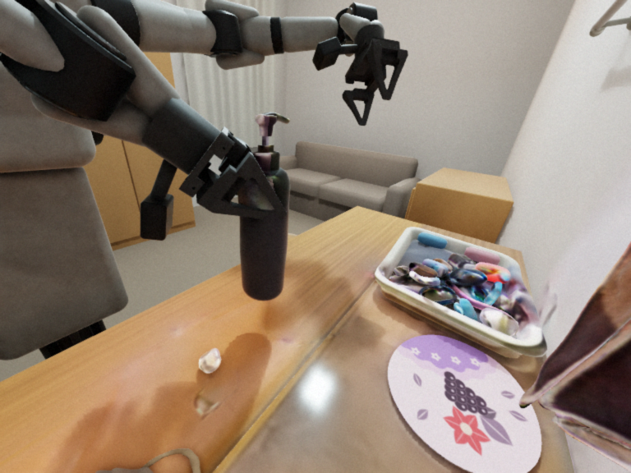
Input: how far is it the grey wall rail at pixel x=601, y=25 to the black pump bottle at pixel x=260, y=277
Output: 945mm.
Input: how far is it the spot at x=516, y=342 to the spot at x=267, y=185
Output: 395mm.
Input: how far is it the spot at x=189, y=44 to the spot at x=508, y=327
Output: 733mm.
Input: how far is it the spot at x=476, y=203 to the spot at x=610, y=418
Output: 1225mm.
Input: I'm trying to figure out if the grey wall rail at pixel x=601, y=25 or the black pump bottle at pixel x=260, y=277 is closer to the camera. Which?
Output: The black pump bottle.
Input: Depth reading at the spot at x=152, y=7?
Output: 378mm.
